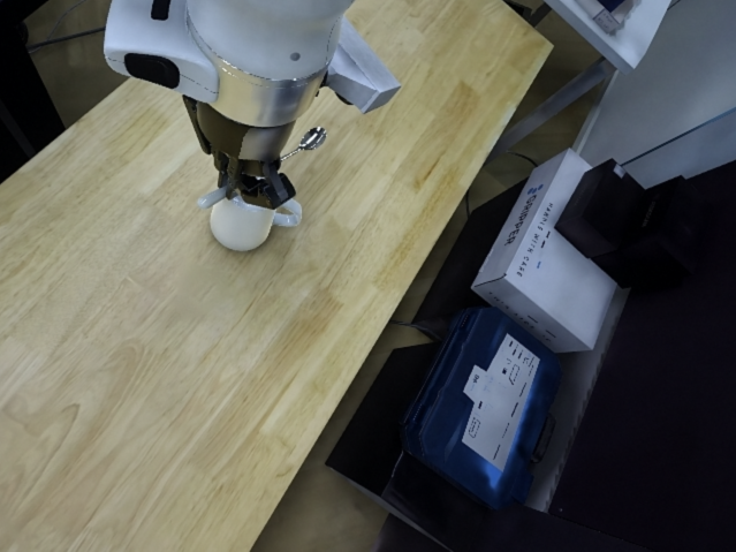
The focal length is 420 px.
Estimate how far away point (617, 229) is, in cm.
91.3
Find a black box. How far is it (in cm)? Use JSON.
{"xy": [662, 250], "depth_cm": 84.2}
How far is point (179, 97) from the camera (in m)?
0.619
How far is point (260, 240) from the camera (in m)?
0.576
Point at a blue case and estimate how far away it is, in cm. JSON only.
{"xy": [497, 428], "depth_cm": 88.3}
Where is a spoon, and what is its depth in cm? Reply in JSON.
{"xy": [309, 140], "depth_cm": 49.8}
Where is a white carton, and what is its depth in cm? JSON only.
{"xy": [525, 288], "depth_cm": 89.2}
